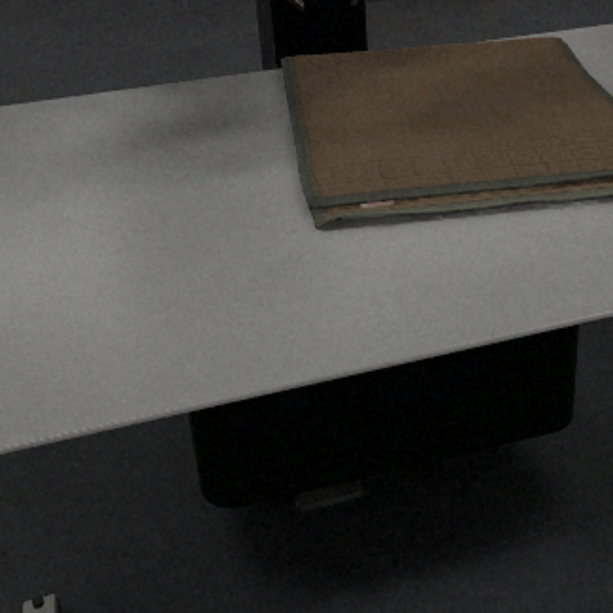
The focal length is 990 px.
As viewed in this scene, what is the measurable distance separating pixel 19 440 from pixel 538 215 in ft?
1.409

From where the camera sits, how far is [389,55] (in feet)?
3.689

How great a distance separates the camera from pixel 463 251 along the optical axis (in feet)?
2.485

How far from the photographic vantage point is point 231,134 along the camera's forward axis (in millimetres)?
990

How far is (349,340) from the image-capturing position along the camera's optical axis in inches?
26.42

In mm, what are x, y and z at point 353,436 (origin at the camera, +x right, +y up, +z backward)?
(71, -189, -1467)

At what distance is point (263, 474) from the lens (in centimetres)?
146.6

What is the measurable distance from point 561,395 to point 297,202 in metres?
0.812

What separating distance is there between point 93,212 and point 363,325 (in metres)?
0.301

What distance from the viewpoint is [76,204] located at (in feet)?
2.892

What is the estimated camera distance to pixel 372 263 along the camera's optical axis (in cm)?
75.5

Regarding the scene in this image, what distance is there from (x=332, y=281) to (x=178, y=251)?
13.6cm

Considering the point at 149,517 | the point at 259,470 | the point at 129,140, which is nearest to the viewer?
the point at 129,140

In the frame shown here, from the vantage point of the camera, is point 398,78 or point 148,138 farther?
point 398,78

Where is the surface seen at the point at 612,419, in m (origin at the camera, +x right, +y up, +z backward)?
(0.554, -0.207, -1.766)

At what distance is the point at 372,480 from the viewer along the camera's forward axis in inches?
66.76

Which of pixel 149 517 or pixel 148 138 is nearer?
pixel 148 138

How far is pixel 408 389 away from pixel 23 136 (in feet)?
2.202

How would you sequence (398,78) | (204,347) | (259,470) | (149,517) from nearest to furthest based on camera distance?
1. (204,347)
2. (398,78)
3. (259,470)
4. (149,517)

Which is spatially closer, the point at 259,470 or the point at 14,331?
the point at 14,331

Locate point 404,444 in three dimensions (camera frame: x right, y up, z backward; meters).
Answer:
(0.149, -0.206, -1.497)

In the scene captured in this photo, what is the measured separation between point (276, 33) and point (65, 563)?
87.9 centimetres

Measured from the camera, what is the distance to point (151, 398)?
63.8cm
